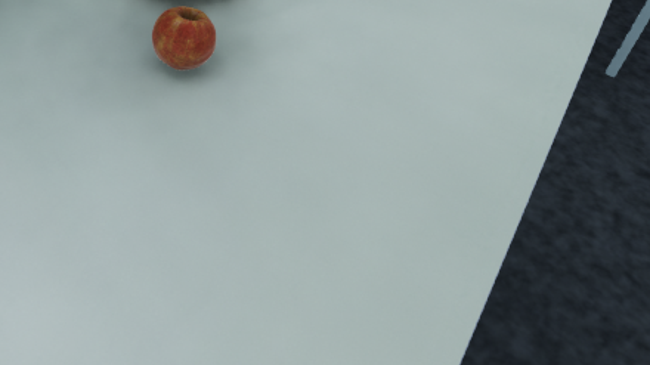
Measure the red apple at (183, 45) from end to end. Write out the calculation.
True size ≈ 7.8 cm
Edges: (183, 5), (183, 70)
Size in pixels = 70 - 5 = 65 px
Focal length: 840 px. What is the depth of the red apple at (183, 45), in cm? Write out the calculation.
Distance = focal length * true size / size in pixels = 840 * 7.8 / 65 = 100.8 cm
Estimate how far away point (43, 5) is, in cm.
108.2
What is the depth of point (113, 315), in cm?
75.4
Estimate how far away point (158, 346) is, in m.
0.740
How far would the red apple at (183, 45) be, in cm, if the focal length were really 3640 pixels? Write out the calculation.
Distance = focal length * true size / size in pixels = 3640 * 7.8 / 65 = 436.8 cm
